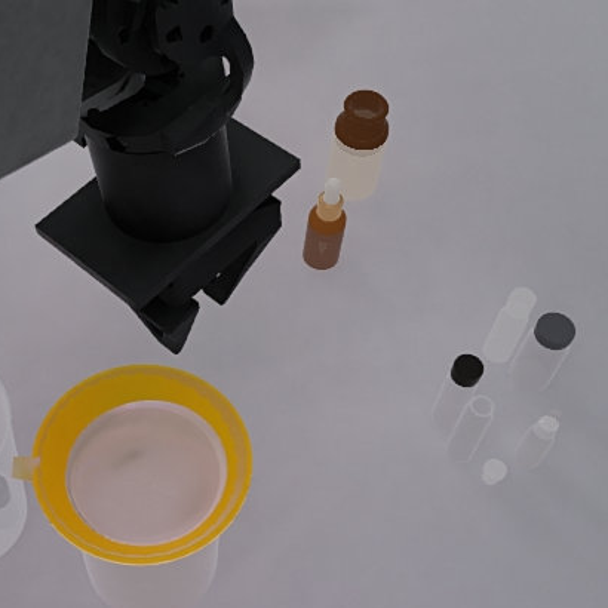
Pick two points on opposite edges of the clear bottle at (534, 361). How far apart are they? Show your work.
Actual size: about 2.9 cm
Edge pixels: (517, 352), (555, 373)
Apparent size = sqrt((555 - 517)^2 + (373 - 352)^2) = 43 px
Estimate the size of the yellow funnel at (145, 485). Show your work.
Actual size: about 11.0 cm
Edge pixels: (69, 542), (240, 416)
Apparent size = sqrt((240 - 69)^2 + (542 - 416)^2) = 212 px
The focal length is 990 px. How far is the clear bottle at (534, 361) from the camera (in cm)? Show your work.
Distance = focal length * actual size / apparent size = 990 * 2.9 / 43 = 66.8 cm
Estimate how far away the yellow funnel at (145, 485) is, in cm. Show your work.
Distance = focal length * actual size / apparent size = 990 * 11.0 / 212 = 51.4 cm
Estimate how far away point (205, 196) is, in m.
0.405
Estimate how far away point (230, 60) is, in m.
0.344
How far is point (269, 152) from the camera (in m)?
0.442
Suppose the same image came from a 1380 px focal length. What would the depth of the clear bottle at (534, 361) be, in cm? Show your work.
Distance = focal length * actual size / apparent size = 1380 * 2.9 / 43 = 93.1 cm
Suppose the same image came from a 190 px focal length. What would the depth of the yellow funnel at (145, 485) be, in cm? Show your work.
Distance = focal length * actual size / apparent size = 190 * 11.0 / 212 = 9.9 cm
